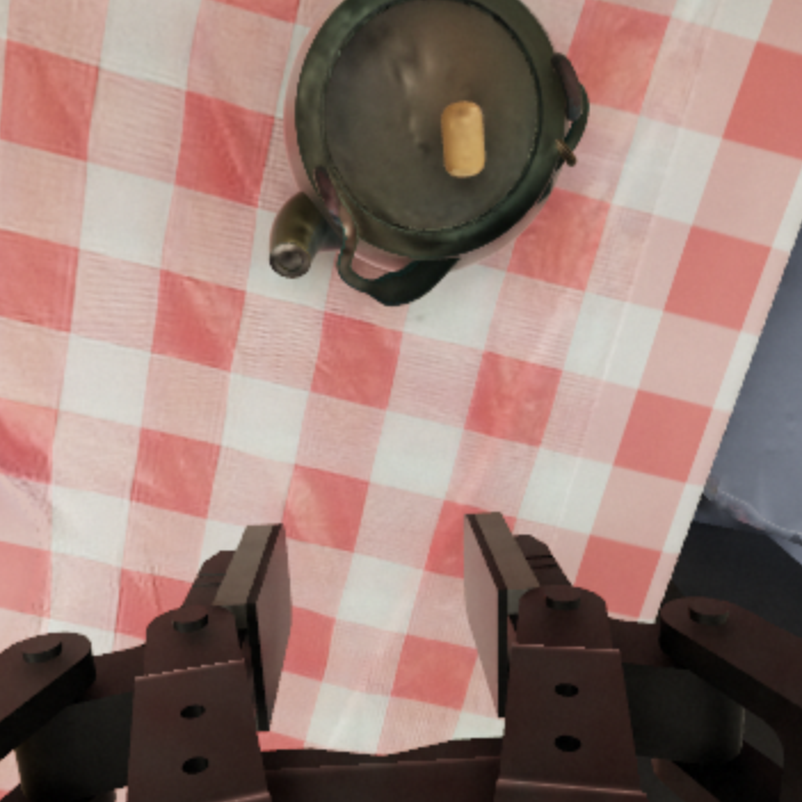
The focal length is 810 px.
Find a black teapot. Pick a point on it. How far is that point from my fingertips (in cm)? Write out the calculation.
Where the fingertips would meet: at (376, 577), depth ≈ 15.3 cm
Black teapot: at (355, 231), depth ≈ 23.1 cm
Ahead = object depth - fingertip depth = 23.1 - 15.3 = 7.8 cm
Right of the fingertips ≈ -0.8 cm
Down from the fingertips ≈ -8.8 cm
Straight-line distance = √(ahead² + right² + down²) = √(7.8² + (-0.8)² + (-8.8)²) = 11.8 cm
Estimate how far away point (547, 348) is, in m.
0.302
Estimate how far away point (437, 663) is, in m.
0.342
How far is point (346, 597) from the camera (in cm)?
33.3
